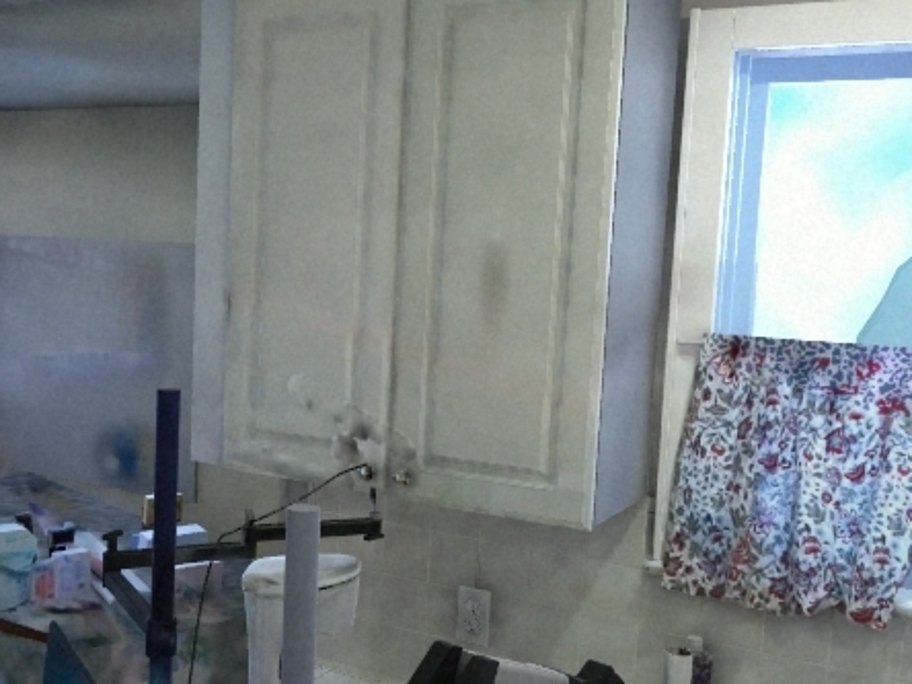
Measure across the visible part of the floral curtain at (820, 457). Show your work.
Real span ≈ 47.1 cm
Edge pixels: (796, 614), (838, 343)
Apparent span = √((838 - 796)² + (614 - 343)²) = 274 px
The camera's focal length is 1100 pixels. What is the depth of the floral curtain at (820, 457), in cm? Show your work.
Distance from the camera = focal length · real span / apparent span = 1100 · 47.1 / 274 = 189.1 cm
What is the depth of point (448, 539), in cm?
227.8
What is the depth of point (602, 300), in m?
1.755
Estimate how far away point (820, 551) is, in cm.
187.5
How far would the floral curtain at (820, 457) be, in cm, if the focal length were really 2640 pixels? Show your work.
Distance from the camera = focal length · real span / apparent span = 2640 · 47.1 / 274 = 453.8 cm
